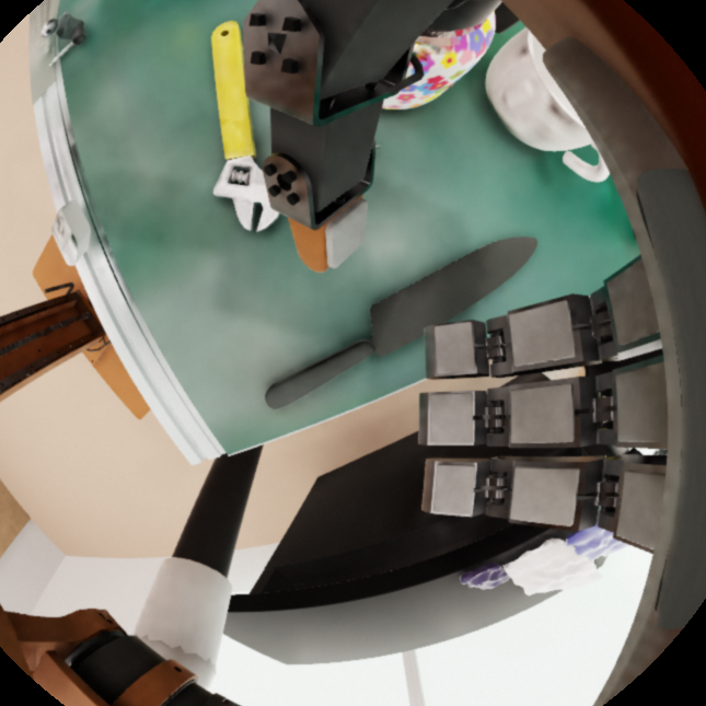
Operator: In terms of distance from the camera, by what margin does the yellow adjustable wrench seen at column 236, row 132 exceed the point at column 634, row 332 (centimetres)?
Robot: 9.4 cm.
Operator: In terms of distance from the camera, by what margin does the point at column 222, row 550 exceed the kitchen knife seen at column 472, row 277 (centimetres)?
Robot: 17.6 cm.
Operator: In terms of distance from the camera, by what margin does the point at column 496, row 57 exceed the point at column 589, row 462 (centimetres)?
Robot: 3.6 cm.
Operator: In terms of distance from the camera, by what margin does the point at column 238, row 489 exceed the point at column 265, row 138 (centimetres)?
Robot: 35.3 cm.
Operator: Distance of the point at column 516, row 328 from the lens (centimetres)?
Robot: 13.8 cm.
